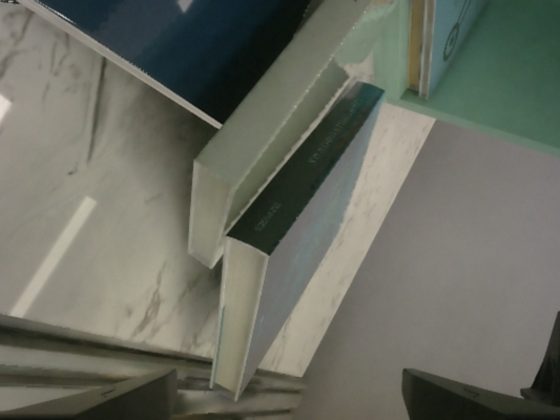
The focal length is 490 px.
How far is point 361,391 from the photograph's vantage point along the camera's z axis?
718 mm

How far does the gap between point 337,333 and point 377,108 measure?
0.46 metres

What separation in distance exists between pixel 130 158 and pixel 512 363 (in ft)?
2.08

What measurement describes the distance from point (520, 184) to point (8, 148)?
29.37 inches

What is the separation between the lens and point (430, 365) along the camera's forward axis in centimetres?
70.4

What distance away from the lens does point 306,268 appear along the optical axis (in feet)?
1.23

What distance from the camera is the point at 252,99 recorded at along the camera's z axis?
19.0 centimetres

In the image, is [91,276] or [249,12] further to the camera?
[91,276]

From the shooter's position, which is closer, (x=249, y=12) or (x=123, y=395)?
(x=123, y=395)

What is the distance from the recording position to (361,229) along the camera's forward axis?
661 mm

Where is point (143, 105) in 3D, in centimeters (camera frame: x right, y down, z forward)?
(-6.5, -5.0, 23.4)

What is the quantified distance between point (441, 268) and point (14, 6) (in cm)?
69.0

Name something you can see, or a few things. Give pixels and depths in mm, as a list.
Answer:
- light blue book [449, 17]: 422 mm

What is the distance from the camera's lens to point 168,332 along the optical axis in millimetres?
337

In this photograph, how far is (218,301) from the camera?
1.252 ft

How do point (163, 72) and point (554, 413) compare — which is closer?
point (554, 413)

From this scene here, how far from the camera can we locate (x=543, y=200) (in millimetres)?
740

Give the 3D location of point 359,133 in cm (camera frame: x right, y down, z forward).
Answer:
(5.8, -5.5, 35.3)
